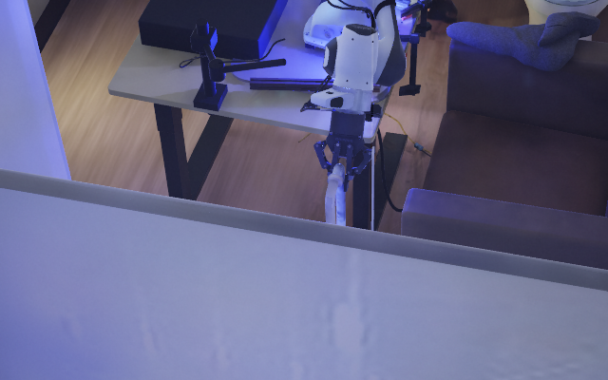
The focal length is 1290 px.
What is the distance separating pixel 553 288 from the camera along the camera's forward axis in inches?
63.67

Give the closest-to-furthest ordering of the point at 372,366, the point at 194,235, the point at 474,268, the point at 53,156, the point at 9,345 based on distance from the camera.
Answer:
the point at 474,268 < the point at 194,235 < the point at 372,366 < the point at 9,345 < the point at 53,156

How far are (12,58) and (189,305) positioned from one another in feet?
3.179

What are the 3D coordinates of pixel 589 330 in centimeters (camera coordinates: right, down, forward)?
(36.9, 18.1, 166.1)

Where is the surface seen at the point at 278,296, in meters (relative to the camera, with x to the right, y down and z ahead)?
(-0.035, 0.147, 1.775)

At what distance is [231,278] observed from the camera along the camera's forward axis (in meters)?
1.771

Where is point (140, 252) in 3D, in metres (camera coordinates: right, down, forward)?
(-0.226, 0.086, 1.777)

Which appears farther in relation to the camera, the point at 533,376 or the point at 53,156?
the point at 53,156

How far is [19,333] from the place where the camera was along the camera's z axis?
2.018m

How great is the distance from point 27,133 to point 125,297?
962mm

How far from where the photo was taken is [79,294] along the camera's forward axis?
1.892 meters

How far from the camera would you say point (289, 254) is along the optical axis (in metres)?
1.698

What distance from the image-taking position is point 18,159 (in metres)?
2.708

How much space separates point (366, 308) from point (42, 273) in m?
0.485

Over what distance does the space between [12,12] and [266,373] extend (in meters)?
1.038

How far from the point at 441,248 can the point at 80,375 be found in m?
0.750

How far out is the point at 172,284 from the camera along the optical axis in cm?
181.6

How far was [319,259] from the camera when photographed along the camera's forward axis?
5.549 feet

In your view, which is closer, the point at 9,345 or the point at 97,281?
the point at 97,281

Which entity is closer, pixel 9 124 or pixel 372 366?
pixel 372 366

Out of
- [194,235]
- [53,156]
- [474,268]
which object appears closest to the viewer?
[474,268]

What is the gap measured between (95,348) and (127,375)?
0.249ft

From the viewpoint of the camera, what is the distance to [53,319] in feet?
6.437
